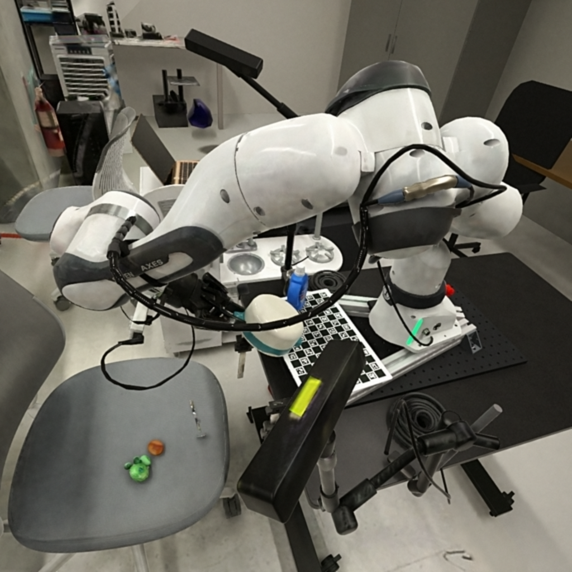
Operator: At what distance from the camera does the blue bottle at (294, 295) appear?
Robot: ~873 mm
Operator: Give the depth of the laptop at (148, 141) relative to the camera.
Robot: ~1319 mm
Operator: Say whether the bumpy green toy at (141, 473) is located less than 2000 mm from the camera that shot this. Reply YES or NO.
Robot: YES
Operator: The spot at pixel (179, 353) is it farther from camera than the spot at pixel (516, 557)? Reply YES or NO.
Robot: YES
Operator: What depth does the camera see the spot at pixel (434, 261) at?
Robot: ~746 mm
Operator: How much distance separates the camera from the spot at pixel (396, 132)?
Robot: ~388 mm
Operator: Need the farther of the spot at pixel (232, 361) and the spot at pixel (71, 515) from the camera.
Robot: the spot at pixel (232, 361)
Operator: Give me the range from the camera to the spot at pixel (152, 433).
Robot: ~960 mm
